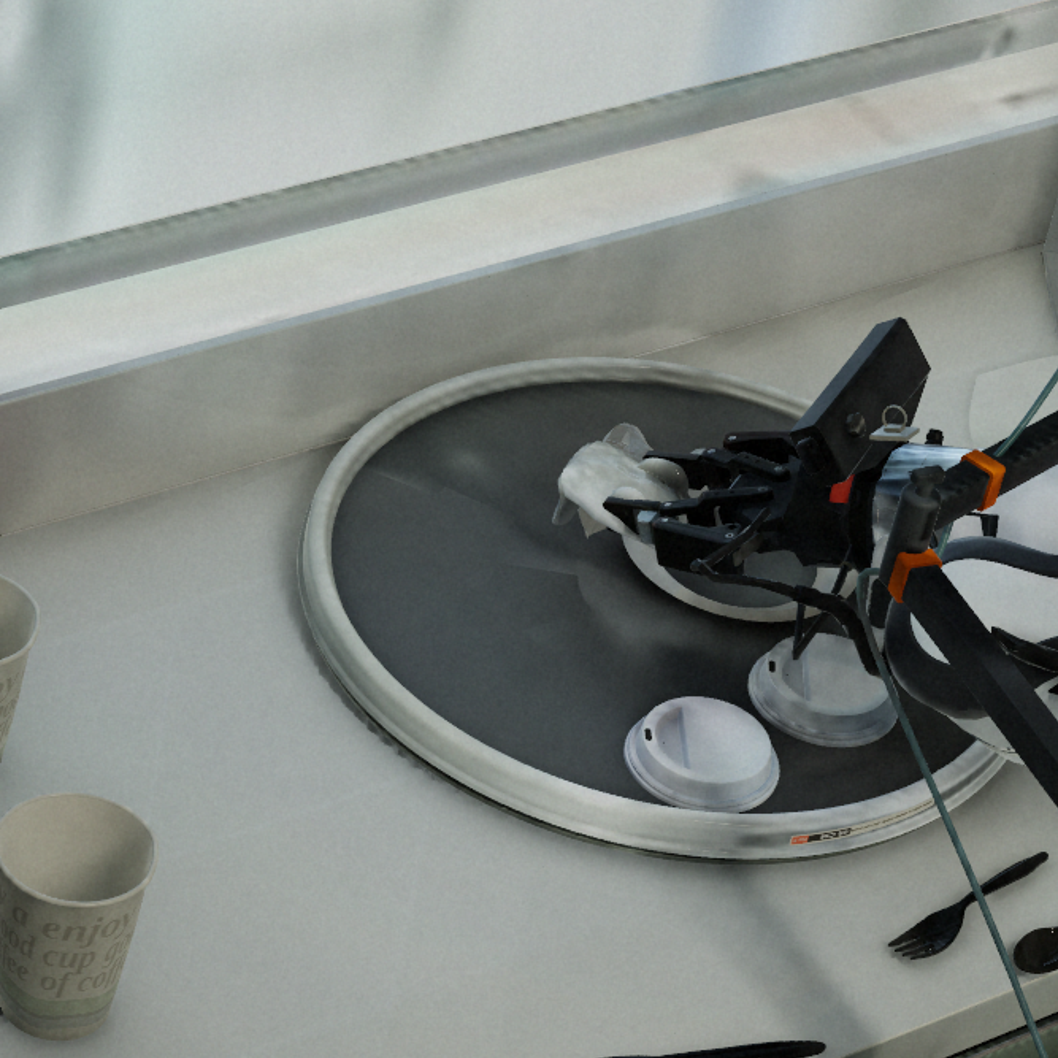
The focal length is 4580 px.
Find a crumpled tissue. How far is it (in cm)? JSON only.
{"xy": [594, 473], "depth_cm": 274.7}
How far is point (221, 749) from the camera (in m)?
2.65
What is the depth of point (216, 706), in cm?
268.2
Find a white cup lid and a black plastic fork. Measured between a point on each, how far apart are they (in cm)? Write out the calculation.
White cup lid: pixel (697, 736), depth ≈ 267.2 cm
Black plastic fork: pixel (939, 936), depth ≈ 262.7 cm
Offset across the image ≈ 17.8 cm
Depth offset = 267.2 - 262.7 = 4.5 cm
Total distance = √(offset across the image² + depth offset²) = √(17.8² + 4.5²) = 18.4 cm
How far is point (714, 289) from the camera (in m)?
3.04
